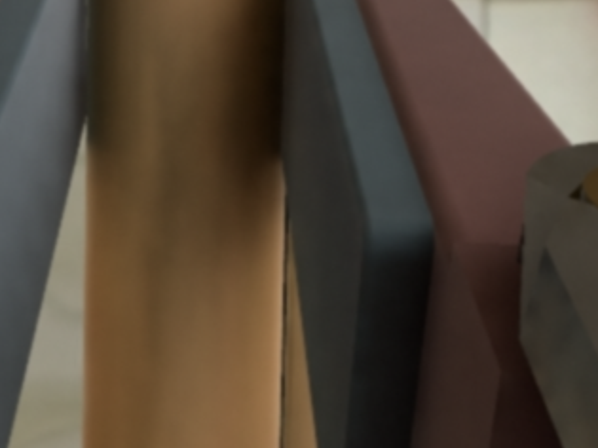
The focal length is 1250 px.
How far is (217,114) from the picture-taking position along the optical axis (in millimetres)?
100

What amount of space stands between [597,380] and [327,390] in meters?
0.032

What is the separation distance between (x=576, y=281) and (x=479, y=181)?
0.018 metres

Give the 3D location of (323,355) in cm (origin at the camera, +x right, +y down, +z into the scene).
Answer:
(0.1, 0.7, 6.8)

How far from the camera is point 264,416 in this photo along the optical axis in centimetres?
10.6

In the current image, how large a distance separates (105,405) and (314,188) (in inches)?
1.47

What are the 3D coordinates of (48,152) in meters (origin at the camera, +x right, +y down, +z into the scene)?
(-0.017, -0.005, 0.083)

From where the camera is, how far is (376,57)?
72mm

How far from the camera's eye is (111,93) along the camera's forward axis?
0.102 meters

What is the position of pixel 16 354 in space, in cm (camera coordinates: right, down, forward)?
(-1.6, 0.7, 7.1)

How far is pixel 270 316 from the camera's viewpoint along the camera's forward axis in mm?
106

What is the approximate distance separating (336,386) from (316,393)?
0.010 metres

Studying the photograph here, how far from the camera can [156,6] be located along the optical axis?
9.9cm

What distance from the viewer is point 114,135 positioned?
0.334ft

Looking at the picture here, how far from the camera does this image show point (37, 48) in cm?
7.5

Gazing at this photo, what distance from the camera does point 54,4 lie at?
8.3cm
